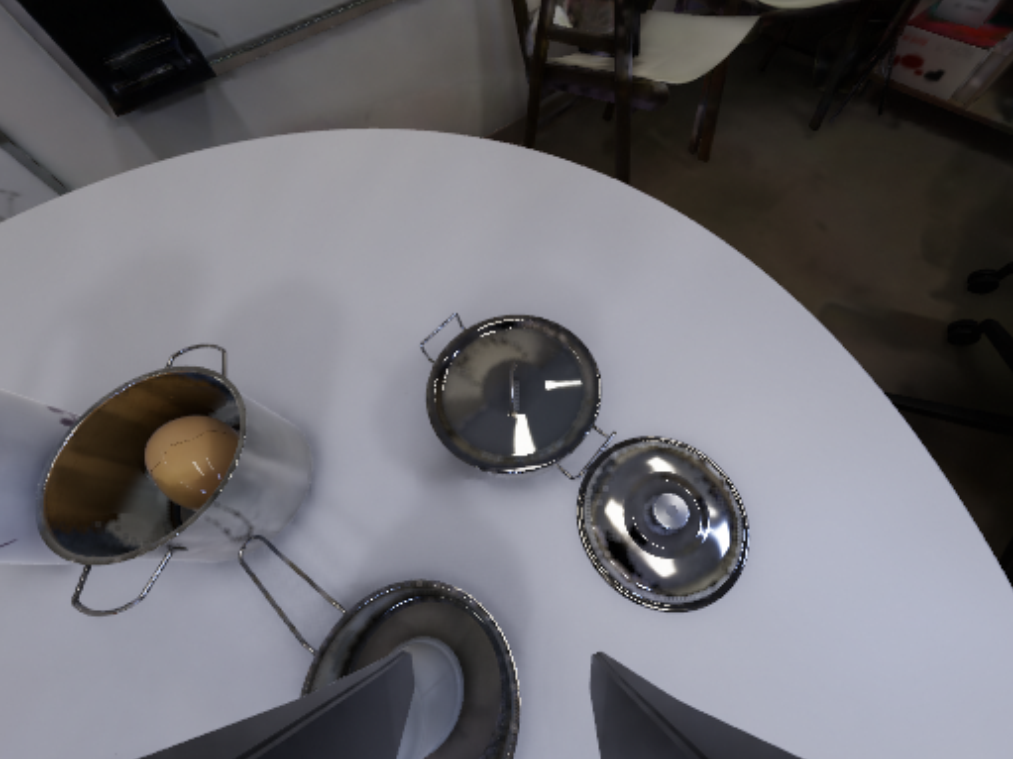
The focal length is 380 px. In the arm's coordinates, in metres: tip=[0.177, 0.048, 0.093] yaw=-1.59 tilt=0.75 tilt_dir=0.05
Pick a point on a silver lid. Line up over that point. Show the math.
Silver lid: pixel (645, 498)
Going straight down, the gripper lands at: (527, 616)
Gap right in the picture: about 0.066 m
Gap up in the picture: about 0.058 m
Picture right, in the arm's axes = (cos(yaw), sin(yaw)) = (cos(-1.59), sin(-1.59)) = (-0.019, -1.000)
Picture up, in the arm's axes = (-sin(yaw), cos(yaw)) = (1.000, -0.019)
Move = gap right * picture right + gap up * picture up = 0.066 * (-0.019, -1.000) + 0.058 * (1.000, -0.019) = (0.057, -0.067) m
Target = tip + move = (0.177, 0.048) + (0.057, -0.067) = (0.234, -0.019) m
Distance to move = sqrt(0.057^2 + (-0.067)^2) = 0.088 m
Lined up before the move (within 0.02 m)? 0.088 >= 0.02, so no
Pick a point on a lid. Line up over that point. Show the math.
Lid: pixel (528, 395)
Going straight down, the gripper lands at: (527, 616)
Gap right in the picture: about 0.003 m
Gap up in the picture: about 0.110 m
Picture right, in the arm's axes = (cos(yaw), sin(yaw)) = (cos(-1.59), sin(-1.59)) = (-0.019, -1.000)
Picture up, in the arm's axes = (-sin(yaw), cos(yaw)) = (1.000, -0.019)
Move = gap right * picture right + gap up * picture up = 0.003 * (-0.019, -1.000) + 0.110 * (1.000, -0.019) = (0.110, -0.005) m
Target = tip + move = (0.177, 0.048) + (0.110, -0.005) = (0.287, 0.043) m
Distance to move = sqrt(0.110^2 + (-0.005)^2) = 0.110 m
Lined up before the move (within 0.02 m)? 0.110 >= 0.02, so no
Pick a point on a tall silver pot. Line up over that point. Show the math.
Tall silver pot: pixel (96, 524)
Going straight down, the gripper lands at: (527, 616)
Gap right in the picture: about -0.213 m
Gap up in the picture: about 0.042 m
Picture right, in the arm's axes = (cos(yaw), sin(yaw)) = (cos(-1.59), sin(-1.59)) = (-0.019, -1.000)
Picture up, in the arm's axes = (-sin(yaw), cos(yaw)) = (1.000, -0.019)
Move = gap right * picture right + gap up * picture up = -0.213 * (-0.019, -1.000) + 0.042 * (1.000, -0.019) = (0.046, 0.212) m
Target = tip + move = (0.177, 0.048) + (0.046, 0.212) = (0.223, 0.260) m
Distance to move = sqrt(0.046^2 + 0.212^2) = 0.217 m
Lined up before the move (within 0.02 m)? 0.217 >= 0.02, so no
